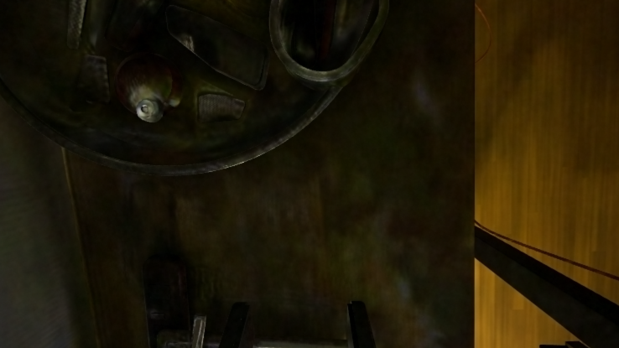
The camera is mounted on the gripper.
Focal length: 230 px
In the depth comparison of point [486, 242] and point [335, 80], the closer one is point [335, 80].
In the depth comparison of point [272, 138] and the small grey angular block at [90, 85], the closer one is point [272, 138].
The z-distance from the camera to the small grey tapered block at [228, 106] is 7.0 inches.
Seen from the camera, point [176, 44] lies at a depth of 7.2 inches.
Along the camera's viewing axis, point [179, 49] is 7.2 inches out.
Along the camera's viewing axis, point [209, 114] is 7.0 inches out.
Looking through the camera, point [44, 81] is about 6.6 inches away.
